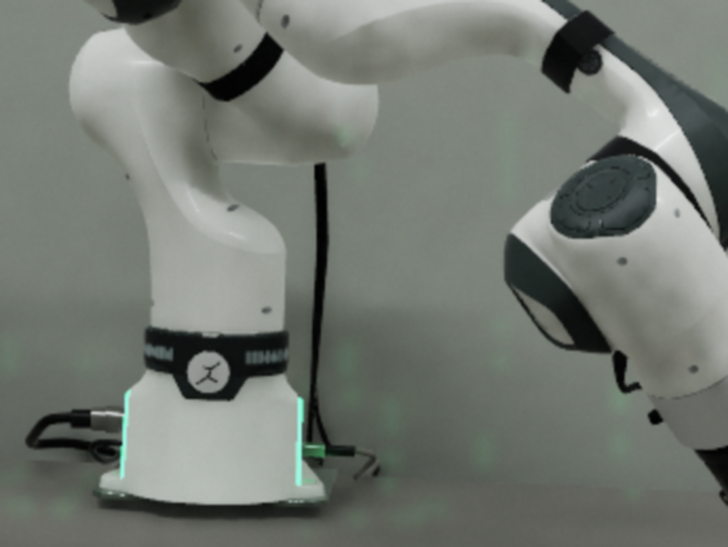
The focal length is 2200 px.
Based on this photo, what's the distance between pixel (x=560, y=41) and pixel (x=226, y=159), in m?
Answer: 0.51m.
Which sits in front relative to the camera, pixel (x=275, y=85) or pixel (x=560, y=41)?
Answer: Pixel (x=560, y=41).
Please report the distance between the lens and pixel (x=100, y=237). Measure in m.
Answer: 2.10m.
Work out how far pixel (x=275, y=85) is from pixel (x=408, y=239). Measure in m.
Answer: 0.34m.
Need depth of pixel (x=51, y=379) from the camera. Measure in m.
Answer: 2.11m.
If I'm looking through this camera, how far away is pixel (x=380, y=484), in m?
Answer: 2.05m.
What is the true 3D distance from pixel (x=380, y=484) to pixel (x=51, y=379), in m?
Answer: 0.33m.
